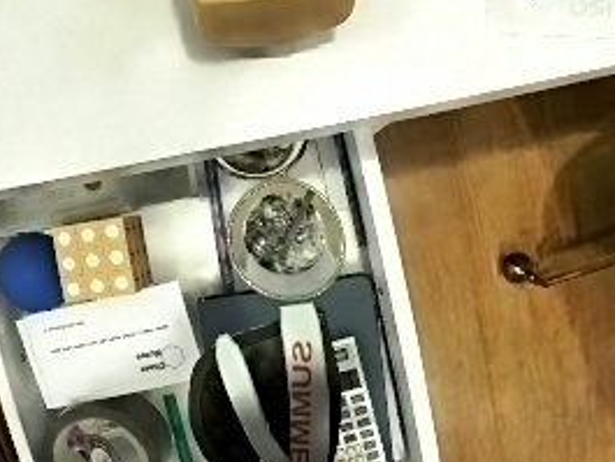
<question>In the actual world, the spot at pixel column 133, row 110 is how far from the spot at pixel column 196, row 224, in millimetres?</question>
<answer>about 254 millimetres</answer>
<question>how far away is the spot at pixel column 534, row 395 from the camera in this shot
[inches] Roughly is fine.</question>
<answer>about 39 inches</answer>
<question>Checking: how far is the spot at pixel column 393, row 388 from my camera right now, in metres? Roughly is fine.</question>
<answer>about 0.46 metres</answer>
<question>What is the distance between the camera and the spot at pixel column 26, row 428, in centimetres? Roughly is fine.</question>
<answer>about 39 centimetres</answer>
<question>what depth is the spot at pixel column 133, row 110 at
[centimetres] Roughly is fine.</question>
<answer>about 19 centimetres</answer>
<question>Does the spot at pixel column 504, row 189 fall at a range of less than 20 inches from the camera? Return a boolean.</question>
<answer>false</answer>
